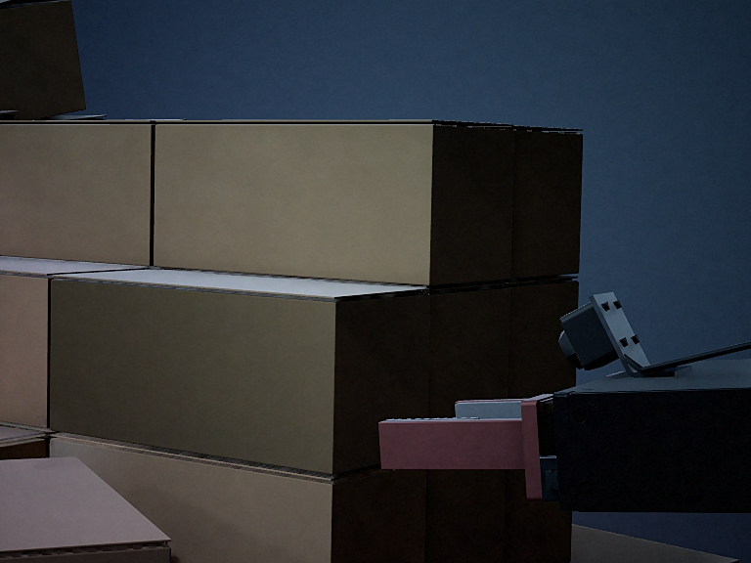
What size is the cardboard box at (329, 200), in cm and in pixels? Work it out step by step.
True size ≈ 23.3 cm
Endpoints: (154, 199), (512, 203)
Size in pixels = √((512 − 154)² + (203 − 199)²) = 358 px
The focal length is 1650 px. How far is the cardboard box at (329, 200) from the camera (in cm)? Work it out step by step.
Distance from the camera = focal length × true size ÷ size in pixels = 1650 × 23.3 ÷ 358 = 107.4 cm
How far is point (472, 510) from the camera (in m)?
0.998
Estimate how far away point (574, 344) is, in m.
0.659
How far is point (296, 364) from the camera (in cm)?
88.8
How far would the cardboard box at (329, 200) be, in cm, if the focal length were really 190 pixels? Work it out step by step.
Distance from the camera = focal length × true size ÷ size in pixels = 190 × 23.3 ÷ 358 = 12.4 cm
